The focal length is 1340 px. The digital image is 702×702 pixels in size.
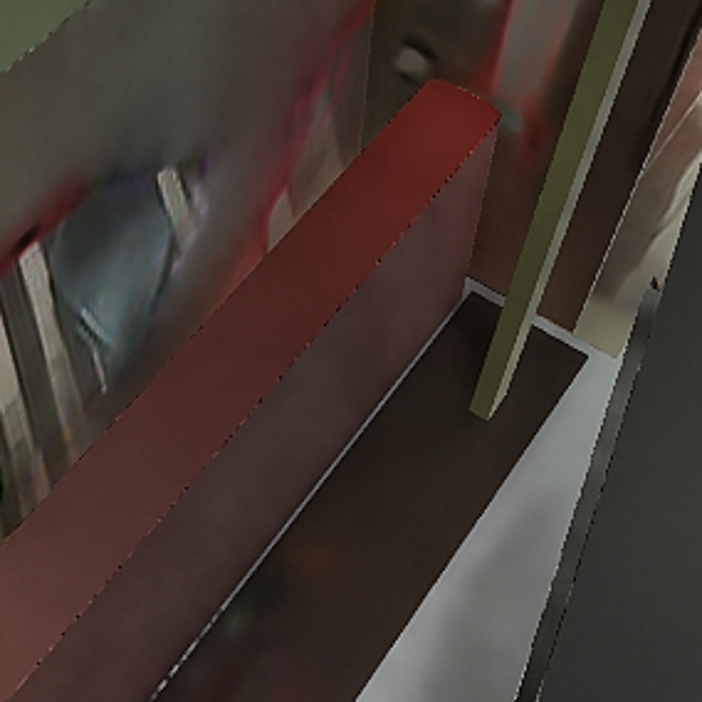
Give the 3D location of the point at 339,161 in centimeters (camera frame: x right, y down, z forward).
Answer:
(-0.8, -13.2, 93.0)

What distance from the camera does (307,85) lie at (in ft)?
2.67

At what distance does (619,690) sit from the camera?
0.50 metres

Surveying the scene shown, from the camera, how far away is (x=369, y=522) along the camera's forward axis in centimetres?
89.4

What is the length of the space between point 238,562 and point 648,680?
1.247 ft

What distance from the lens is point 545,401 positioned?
0.95 meters

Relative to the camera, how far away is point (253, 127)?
77.8cm

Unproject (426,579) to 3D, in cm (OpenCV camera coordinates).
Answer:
(4.9, 14.7, 87.4)

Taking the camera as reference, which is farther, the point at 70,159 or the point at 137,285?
the point at 137,285

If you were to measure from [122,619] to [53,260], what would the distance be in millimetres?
189

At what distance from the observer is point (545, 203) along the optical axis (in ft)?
2.41

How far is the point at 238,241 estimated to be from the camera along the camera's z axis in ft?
2.78

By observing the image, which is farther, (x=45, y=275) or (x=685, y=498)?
(x=45, y=275)

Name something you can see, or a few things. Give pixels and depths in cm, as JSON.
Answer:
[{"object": "long red box", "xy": [218, 441], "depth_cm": 70.1}]

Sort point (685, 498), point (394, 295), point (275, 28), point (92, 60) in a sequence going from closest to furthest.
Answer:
point (685, 498)
point (92, 60)
point (275, 28)
point (394, 295)

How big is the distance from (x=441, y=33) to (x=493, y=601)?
364mm

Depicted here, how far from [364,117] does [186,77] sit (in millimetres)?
279

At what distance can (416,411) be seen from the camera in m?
0.94
